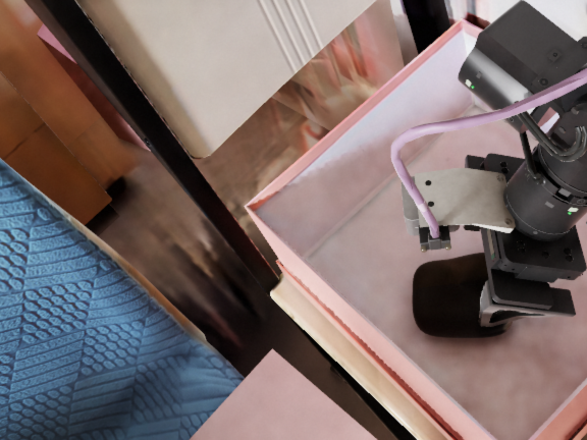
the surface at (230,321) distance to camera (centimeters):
120.6
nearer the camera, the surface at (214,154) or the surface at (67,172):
surface at (67,172)
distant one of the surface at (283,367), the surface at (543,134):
surface at (283,367)
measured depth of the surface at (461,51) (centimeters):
69.9
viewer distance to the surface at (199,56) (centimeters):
54.0
